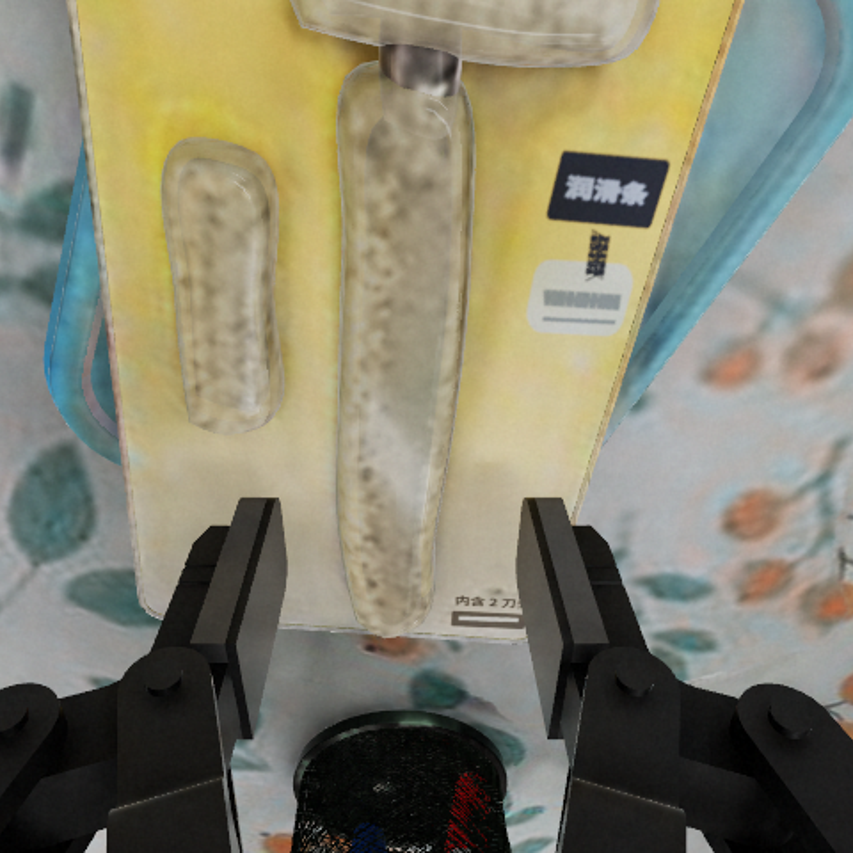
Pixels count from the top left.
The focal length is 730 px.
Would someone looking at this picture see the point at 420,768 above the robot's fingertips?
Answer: No.
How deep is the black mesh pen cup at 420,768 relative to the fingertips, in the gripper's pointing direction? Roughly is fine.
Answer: 5 cm.
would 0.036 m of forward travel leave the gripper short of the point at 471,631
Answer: No.
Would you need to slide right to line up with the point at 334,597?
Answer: No.
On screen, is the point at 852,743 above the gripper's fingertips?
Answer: No.
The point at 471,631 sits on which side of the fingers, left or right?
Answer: Right.
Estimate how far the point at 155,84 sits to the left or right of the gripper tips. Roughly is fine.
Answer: Left 4 cm.
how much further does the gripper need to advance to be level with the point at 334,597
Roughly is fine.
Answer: 2 cm.
